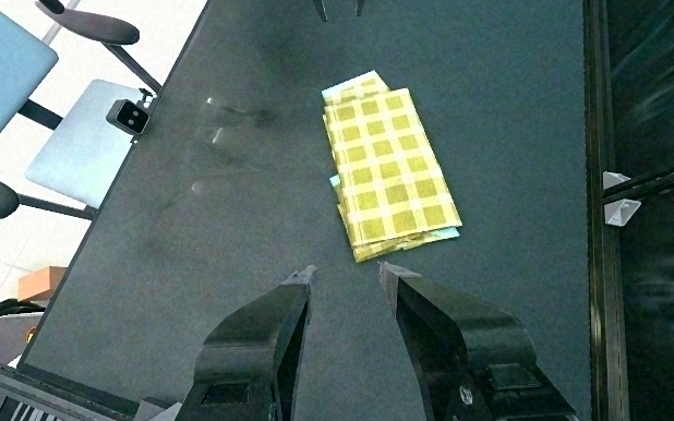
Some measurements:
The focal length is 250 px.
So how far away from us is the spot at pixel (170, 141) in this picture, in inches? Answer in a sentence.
The depth of the spot at pixel (170, 141) is 17.6 inches.
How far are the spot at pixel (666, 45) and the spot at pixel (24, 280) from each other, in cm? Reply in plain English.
Straight-line distance, the spot at pixel (666, 45) to the spot at pixel (24, 280): 207.2 centimetres.
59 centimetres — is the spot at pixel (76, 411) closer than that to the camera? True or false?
True
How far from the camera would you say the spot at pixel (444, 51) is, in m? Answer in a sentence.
The range from the camera to the spot at pixel (444, 51) is 0.440 metres.
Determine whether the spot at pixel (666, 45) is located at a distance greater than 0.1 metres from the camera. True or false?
True
